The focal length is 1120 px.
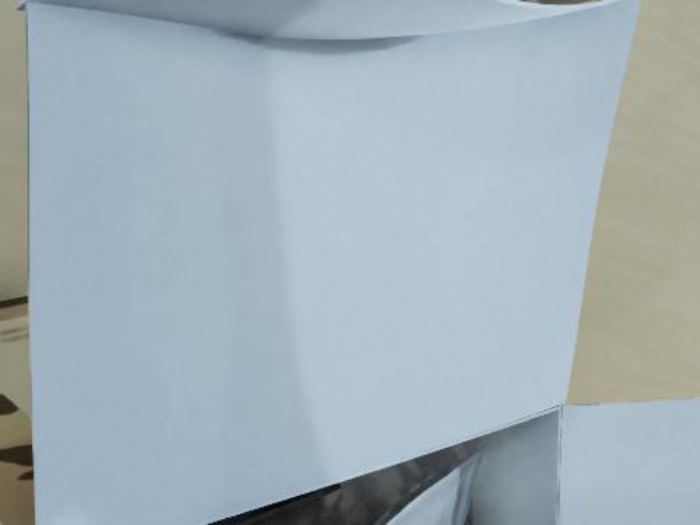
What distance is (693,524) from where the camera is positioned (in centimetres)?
17.4

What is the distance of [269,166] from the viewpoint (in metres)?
0.118

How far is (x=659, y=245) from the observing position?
337 millimetres

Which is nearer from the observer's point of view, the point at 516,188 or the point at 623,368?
the point at 516,188

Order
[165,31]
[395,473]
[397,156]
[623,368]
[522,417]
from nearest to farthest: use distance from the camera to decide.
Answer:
1. [165,31]
2. [397,156]
3. [522,417]
4. [395,473]
5. [623,368]

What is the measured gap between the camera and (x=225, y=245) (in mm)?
118

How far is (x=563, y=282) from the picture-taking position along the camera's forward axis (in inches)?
6.05

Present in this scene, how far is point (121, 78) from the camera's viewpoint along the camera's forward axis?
103 mm

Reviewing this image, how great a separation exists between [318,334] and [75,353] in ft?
0.101

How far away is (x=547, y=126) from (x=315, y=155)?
3.6 centimetres

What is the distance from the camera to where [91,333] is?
11.3 centimetres

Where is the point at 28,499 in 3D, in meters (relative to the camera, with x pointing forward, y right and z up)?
(0.138, -0.040, -0.029)

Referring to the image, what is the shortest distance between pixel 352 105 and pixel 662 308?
245 millimetres

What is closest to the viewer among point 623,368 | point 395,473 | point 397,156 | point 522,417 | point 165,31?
point 165,31

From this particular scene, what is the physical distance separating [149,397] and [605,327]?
232 millimetres

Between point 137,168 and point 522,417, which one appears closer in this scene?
point 137,168

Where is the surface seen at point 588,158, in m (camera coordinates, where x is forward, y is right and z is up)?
(0.147, 0.031, 0.014)

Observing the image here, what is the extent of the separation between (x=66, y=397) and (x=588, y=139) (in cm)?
7.4

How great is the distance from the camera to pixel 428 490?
169 mm

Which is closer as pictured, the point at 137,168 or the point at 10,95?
the point at 137,168

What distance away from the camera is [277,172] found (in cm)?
11.9

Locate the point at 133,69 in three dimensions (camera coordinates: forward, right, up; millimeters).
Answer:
(103, -20, 18)

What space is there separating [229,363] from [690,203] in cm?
24.7
